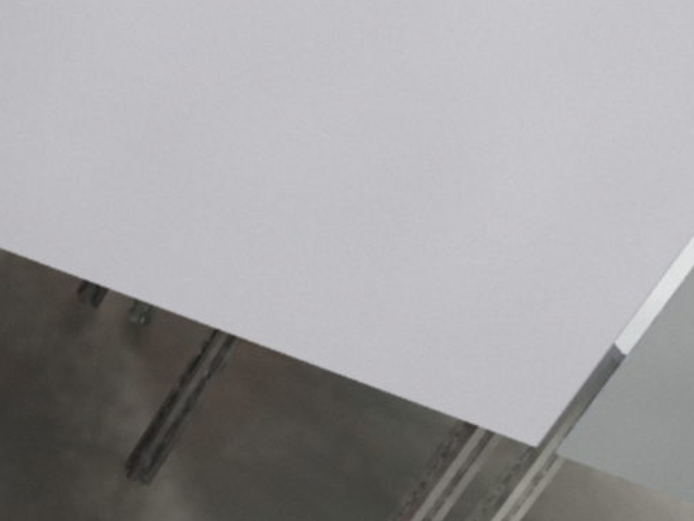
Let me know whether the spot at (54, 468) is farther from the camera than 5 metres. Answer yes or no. no
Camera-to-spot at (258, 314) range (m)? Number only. 1.52
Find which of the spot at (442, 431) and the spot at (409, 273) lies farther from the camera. spot at (442, 431)
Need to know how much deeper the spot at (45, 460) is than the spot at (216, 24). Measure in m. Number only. 1.01
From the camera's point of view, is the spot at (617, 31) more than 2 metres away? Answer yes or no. no
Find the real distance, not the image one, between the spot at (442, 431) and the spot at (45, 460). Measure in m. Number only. 1.18
